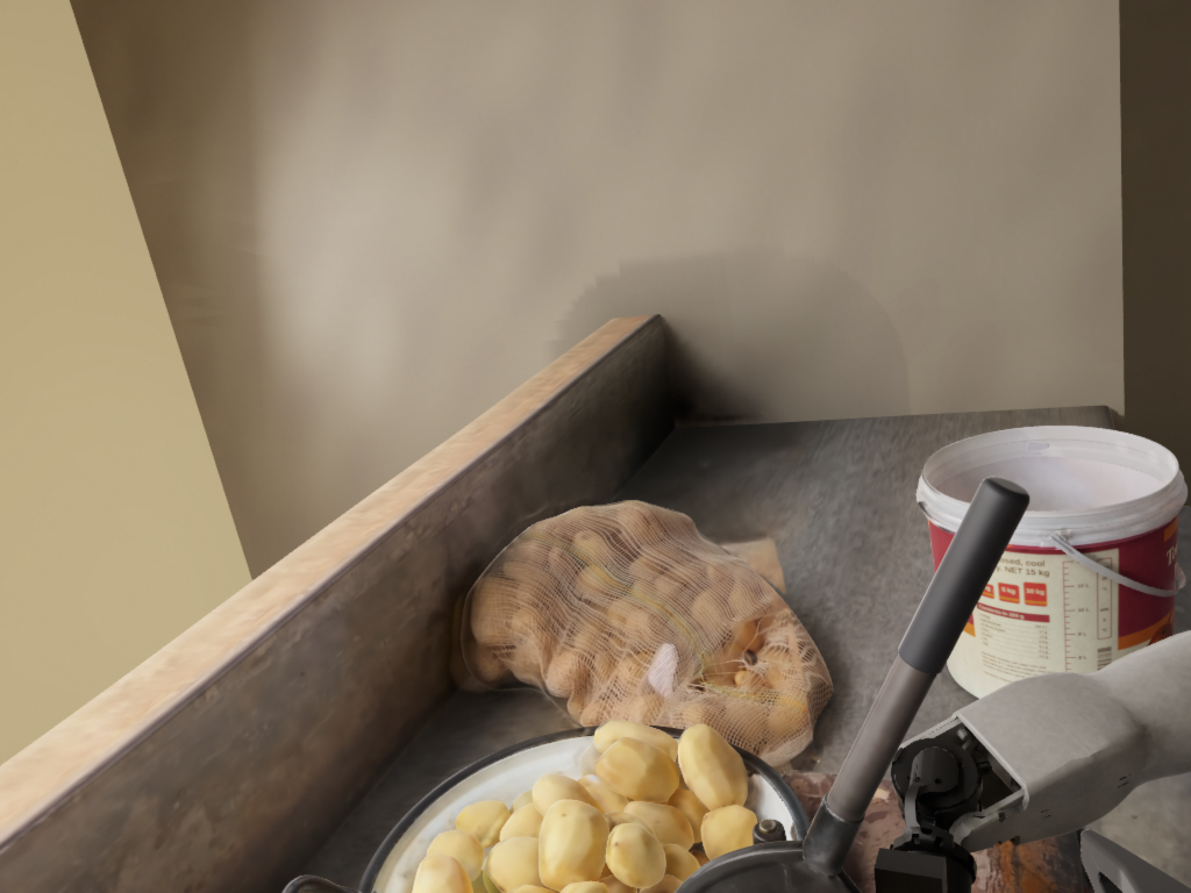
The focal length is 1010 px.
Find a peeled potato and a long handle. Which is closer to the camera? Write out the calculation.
Peeled potato: at (625, 862), depth ≈ 95.1 cm
Long handle: at (912, 661), depth ≈ 52.9 cm
Comparison: 52.9 < 95.1
Closer to the camera: long handle
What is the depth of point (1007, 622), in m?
1.240
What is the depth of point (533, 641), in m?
1.461
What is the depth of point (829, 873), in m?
0.587
